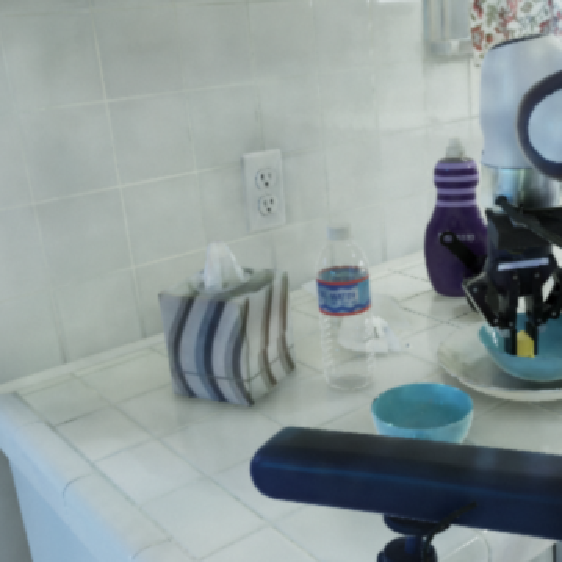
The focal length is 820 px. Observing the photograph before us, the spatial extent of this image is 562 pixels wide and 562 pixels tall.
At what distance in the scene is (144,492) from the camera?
805 mm

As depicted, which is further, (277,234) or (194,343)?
(277,234)

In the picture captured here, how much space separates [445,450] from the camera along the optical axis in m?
0.39

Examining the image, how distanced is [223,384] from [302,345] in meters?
0.18

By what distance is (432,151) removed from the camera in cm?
140.8

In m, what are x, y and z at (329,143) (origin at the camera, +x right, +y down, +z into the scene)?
(0.077, -0.215, 1.278)

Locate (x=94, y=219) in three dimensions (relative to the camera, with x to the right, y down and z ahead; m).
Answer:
(-0.239, -0.079, 1.090)

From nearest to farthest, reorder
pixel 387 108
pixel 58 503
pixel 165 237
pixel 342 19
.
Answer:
pixel 58 503 < pixel 165 237 < pixel 342 19 < pixel 387 108

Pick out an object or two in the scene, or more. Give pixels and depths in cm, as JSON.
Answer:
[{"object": "striped tissue box", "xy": [230, 362], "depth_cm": 94.4}, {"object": "clear water bottle", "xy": [349, 348], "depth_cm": 94.3}]

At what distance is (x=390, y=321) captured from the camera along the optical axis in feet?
3.73

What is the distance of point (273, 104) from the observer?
1.21 m

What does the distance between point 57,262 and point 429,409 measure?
51.9cm

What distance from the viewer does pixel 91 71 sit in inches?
41.24

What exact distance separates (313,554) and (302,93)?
750mm

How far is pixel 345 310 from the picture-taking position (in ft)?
3.04

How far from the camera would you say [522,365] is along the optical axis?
883 millimetres

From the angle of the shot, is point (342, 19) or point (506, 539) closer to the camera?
point (506, 539)

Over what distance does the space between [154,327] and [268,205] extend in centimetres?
24.6
